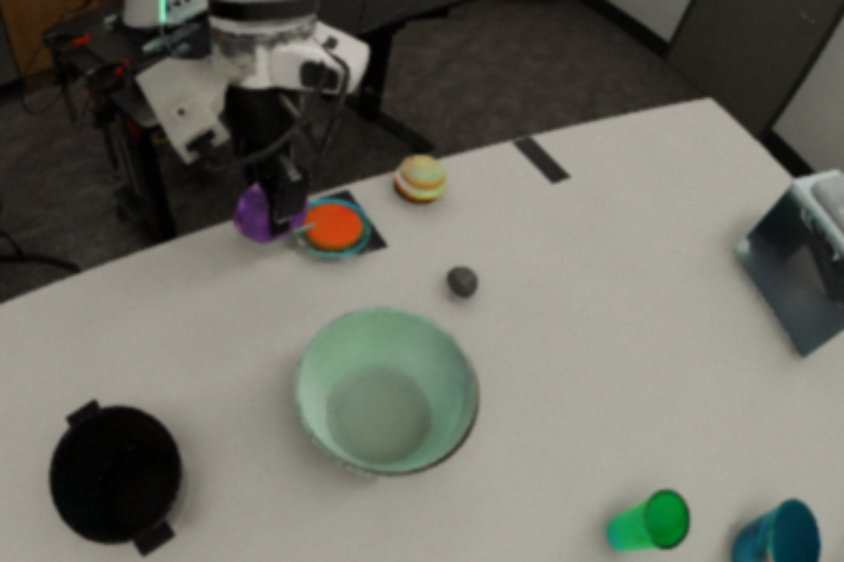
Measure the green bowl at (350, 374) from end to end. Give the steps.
Actual size ~ 16.3 cm
Endpoints: (294, 391), (479, 391)
Apparent size = 479 - 294 = 185 px
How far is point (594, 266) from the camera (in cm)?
64.7
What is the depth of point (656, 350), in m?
0.575
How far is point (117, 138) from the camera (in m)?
1.802
